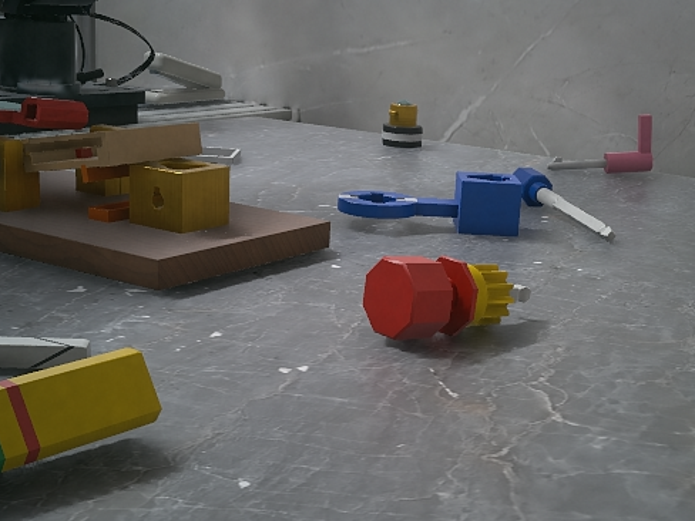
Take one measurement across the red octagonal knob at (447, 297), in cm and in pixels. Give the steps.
Actual size ≈ 3.3 cm
Edge pixels: (447, 256), (447, 334)
Apparent size = 334 − 256 = 78 px
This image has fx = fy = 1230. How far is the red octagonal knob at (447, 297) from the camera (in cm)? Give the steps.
Depth = focal length × actual size ÷ apparent size = 1230 × 3.3 ÷ 78 = 52.0 cm
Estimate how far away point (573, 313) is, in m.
0.573
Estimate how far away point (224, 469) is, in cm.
37.1
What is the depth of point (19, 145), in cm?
62.2
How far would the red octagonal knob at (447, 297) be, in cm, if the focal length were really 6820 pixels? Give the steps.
Depth = focal length × actual size ÷ apparent size = 6820 × 3.3 ÷ 78 = 288.5 cm
